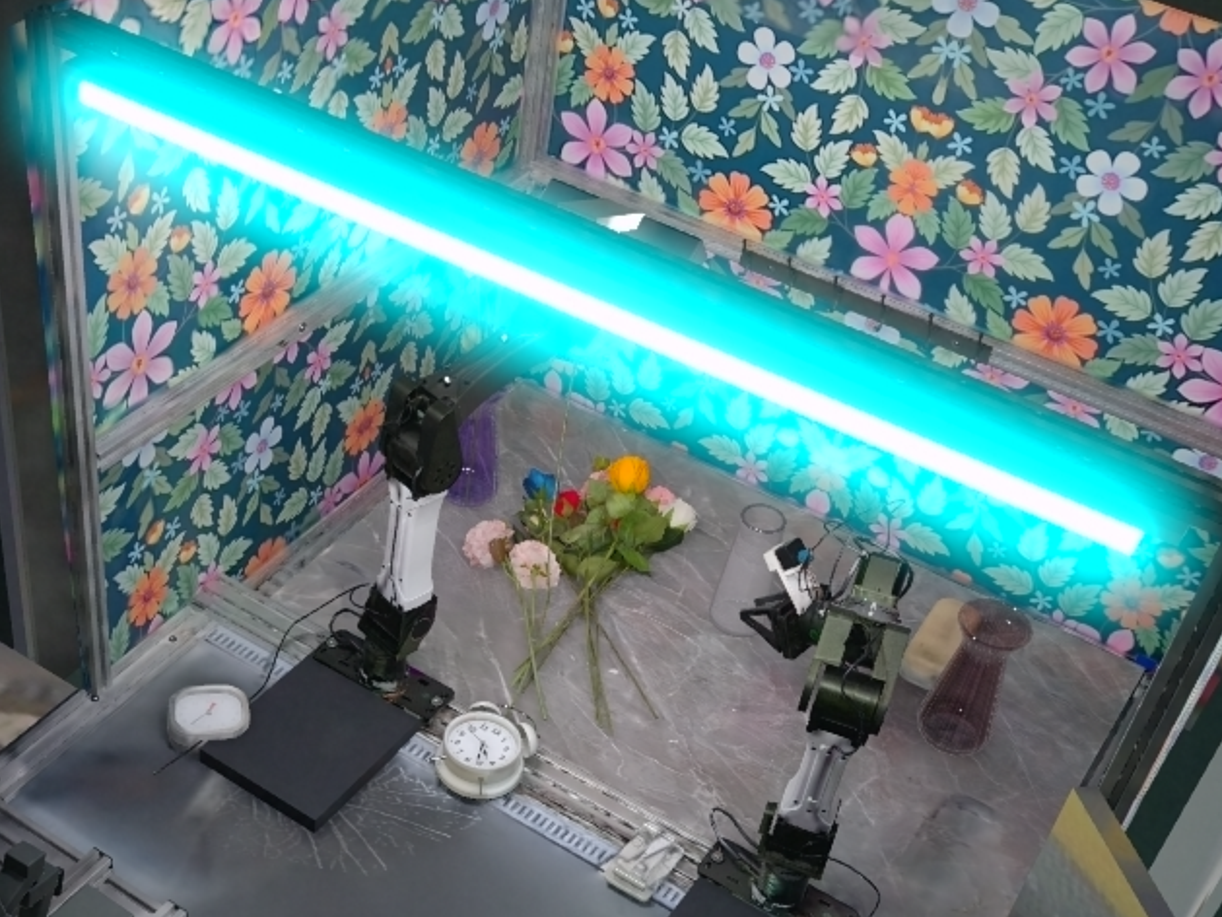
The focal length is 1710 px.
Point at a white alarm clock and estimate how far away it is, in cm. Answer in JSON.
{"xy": [490, 770], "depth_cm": 221.4}
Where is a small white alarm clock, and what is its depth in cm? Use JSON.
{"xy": [197, 713], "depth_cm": 227.7}
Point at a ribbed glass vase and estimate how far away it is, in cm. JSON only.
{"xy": [985, 632], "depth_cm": 231.6}
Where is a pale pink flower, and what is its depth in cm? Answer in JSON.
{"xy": [523, 564], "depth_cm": 256.4}
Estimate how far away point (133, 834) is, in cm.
216.7
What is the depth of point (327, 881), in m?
2.14
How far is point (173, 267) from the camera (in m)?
2.11
